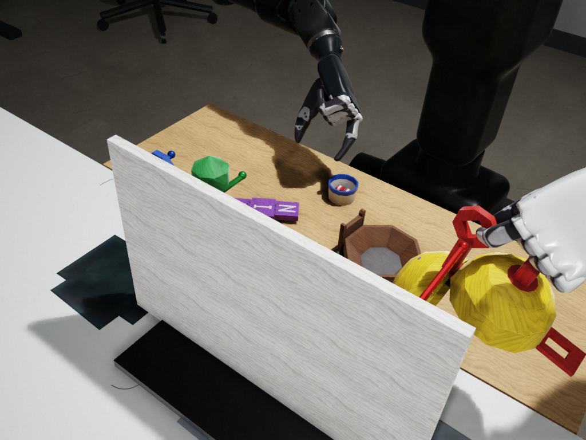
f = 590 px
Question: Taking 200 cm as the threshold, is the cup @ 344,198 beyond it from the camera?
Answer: No.

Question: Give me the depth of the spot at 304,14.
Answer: 92.4 cm.

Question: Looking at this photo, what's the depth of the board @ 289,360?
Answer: 60.1 cm.

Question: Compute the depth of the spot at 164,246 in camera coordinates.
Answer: 63.7 cm.

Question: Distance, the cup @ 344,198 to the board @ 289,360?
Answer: 38.9 cm.

